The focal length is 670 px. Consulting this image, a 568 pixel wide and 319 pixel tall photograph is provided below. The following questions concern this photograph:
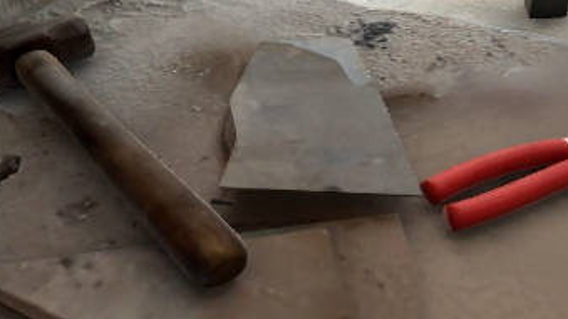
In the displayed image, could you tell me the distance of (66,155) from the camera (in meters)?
0.430

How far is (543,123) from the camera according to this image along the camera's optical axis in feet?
1.385

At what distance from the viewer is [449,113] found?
0.437m

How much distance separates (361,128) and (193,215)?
12.9 centimetres

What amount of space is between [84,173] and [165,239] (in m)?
0.115

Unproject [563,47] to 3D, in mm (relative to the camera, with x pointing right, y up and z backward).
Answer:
(205, 82, -497)

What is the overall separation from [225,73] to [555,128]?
0.231 m

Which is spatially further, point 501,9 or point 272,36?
point 501,9

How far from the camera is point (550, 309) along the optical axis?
30.7cm

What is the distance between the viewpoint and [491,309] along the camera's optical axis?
1.014 ft

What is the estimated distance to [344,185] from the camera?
358 mm

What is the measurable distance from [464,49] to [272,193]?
0.692ft

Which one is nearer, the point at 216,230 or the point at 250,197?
the point at 216,230

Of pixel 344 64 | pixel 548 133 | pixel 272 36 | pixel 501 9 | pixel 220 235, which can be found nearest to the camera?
pixel 220 235

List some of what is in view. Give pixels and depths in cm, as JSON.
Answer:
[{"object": "wooden handled hammer", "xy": [220, 254], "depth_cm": 30.6}, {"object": "red handled pliers", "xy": [531, 190], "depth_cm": 35.3}, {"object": "grey sheet scrap", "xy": [292, 101], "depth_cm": 42.8}]

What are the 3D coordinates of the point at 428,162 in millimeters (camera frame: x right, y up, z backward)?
(85, -1, -399)

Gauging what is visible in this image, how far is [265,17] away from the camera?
1.874 feet

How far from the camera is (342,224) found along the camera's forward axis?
35.1 cm
